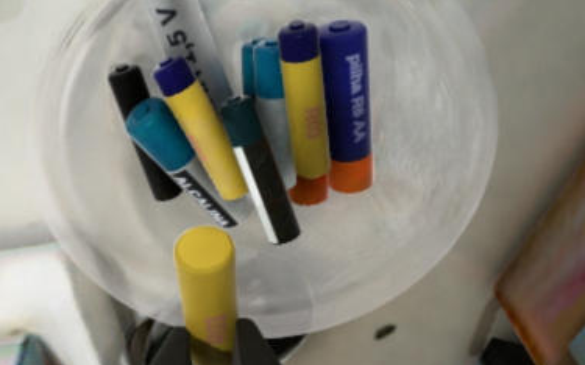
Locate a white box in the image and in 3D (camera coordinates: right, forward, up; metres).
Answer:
[16,304], at (-0.079, 0.166, -0.035)

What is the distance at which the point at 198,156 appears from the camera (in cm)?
16.0

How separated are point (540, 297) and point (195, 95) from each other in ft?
0.40

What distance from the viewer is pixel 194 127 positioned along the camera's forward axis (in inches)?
6.03

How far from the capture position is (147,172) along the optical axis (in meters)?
0.17

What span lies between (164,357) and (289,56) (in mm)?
79

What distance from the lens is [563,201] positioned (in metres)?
0.20

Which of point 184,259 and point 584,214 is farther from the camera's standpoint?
point 584,214

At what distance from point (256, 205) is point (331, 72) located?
0.132 feet

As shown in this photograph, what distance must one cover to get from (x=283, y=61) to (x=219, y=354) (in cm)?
7.2

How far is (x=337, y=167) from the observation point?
6.56 inches

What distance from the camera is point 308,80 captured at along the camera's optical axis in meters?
0.15

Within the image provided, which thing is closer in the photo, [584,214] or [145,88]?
[145,88]

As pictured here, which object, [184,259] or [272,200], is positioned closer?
[184,259]

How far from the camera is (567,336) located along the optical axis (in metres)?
0.18

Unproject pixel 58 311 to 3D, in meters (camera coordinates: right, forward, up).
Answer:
(-0.066, 0.165, -0.037)

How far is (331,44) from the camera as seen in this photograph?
146 mm

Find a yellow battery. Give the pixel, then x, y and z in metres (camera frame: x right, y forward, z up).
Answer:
[202, 283], at (-0.014, 0.091, -0.015)

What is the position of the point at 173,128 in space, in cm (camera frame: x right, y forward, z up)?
(-3.1, 15.6, 1.4)
